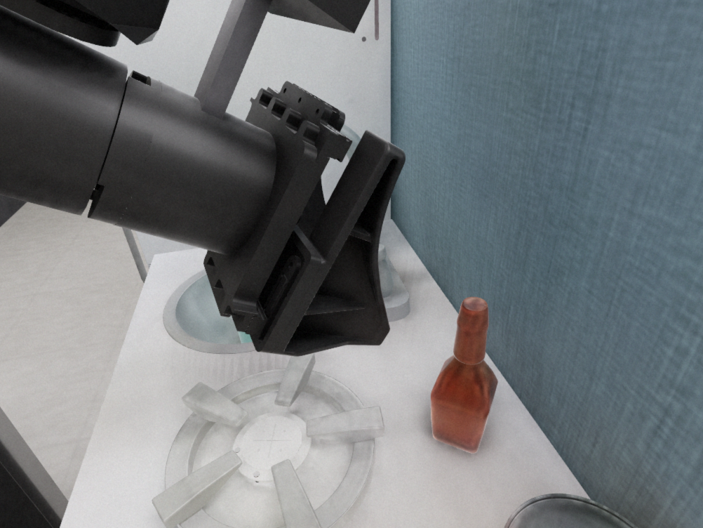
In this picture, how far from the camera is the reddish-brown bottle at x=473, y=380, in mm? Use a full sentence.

The reddish-brown bottle at x=473, y=380 appears at a camera distance of 243 mm.

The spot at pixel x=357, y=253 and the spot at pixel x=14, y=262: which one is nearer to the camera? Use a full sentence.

In the depth comparison of the spot at pixel x=357, y=253 and the spot at pixel x=14, y=262, the closer one is the spot at pixel x=357, y=253.

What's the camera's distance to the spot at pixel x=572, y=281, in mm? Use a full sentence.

From the viewpoint of this photo, the spot at pixel x=572, y=281 is 227 mm away.

